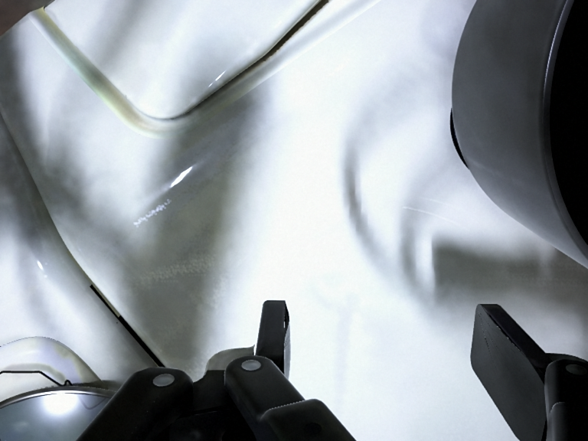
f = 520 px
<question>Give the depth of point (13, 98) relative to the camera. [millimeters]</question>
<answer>346 mm</answer>
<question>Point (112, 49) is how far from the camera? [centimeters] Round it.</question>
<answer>33 cm</answer>
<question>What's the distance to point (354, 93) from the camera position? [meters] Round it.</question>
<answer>0.30 m</answer>
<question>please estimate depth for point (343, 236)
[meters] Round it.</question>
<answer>0.32 m</answer>
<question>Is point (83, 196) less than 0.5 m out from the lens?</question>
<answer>yep</answer>
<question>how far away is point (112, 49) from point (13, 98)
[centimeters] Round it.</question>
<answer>8 cm</answer>
